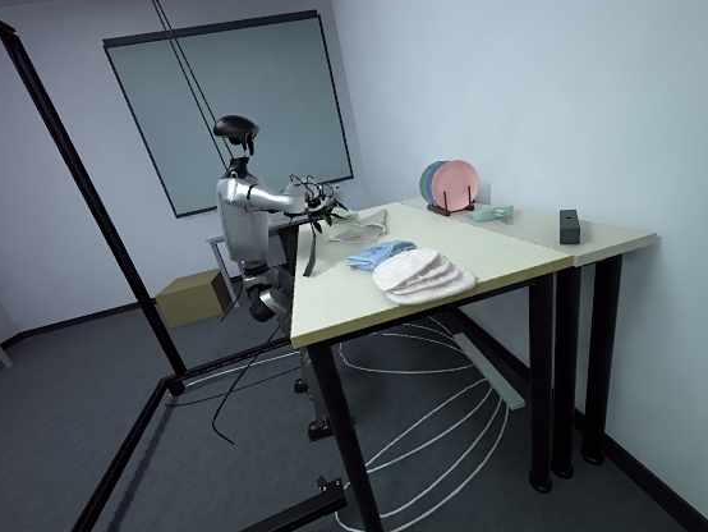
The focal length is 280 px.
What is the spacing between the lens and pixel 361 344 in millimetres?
1736

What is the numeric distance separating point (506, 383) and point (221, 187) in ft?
4.481

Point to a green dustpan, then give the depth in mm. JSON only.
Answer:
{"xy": [486, 212], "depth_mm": 905}

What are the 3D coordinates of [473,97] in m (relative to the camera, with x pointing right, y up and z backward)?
(0.477, 0.673, -1.054)

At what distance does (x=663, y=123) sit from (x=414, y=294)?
0.617 m

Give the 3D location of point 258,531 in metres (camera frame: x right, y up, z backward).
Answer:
(-0.270, -0.756, -0.831)

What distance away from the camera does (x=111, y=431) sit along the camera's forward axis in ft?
5.019

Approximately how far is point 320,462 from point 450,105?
1.608 metres

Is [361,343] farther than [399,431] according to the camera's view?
Yes

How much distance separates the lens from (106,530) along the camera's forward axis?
1.069 meters

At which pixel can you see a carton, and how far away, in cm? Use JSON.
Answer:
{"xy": [201, 290], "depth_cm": 251.4}

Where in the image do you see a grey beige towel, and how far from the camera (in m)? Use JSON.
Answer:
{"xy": [369, 228], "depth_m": 1.167}

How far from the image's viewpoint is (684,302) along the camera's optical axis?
588mm

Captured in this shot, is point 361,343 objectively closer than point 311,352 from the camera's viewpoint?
No

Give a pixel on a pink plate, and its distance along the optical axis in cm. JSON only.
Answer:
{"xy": [463, 175], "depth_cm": 109.5}

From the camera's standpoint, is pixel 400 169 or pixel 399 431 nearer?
pixel 399 431

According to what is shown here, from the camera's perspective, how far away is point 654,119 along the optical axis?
0.543 metres

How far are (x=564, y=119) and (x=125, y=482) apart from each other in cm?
208.7

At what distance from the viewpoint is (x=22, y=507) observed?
48.74 inches

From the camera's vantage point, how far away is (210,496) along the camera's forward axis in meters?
1.091

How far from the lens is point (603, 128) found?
63.9 centimetres

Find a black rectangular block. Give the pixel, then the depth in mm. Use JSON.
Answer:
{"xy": [566, 234], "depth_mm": 620}
